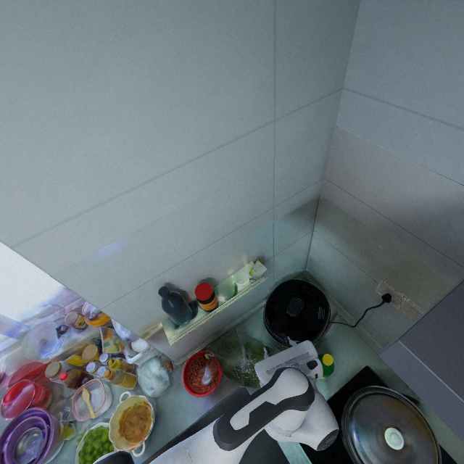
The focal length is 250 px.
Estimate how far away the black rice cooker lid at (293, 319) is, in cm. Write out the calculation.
Real size ≈ 29.4 cm
Edges: (282, 343), (312, 283)
Apparent size = √((312 − 282)² + (343 − 283)²) = 67 px
Depth = focal length × real size / apparent size = 250 × 29.4 / 67 = 109.7 cm
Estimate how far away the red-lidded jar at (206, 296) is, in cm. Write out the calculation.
Real size ≈ 6.2 cm
Edges: (198, 301), (215, 293)
Apparent size = √((215 − 198)² + (301 − 293)²) = 19 px
Depth = focal length × real size / apparent size = 250 × 6.2 / 19 = 81.6 cm
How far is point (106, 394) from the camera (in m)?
1.110
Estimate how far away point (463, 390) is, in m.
0.241
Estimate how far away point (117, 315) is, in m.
0.730
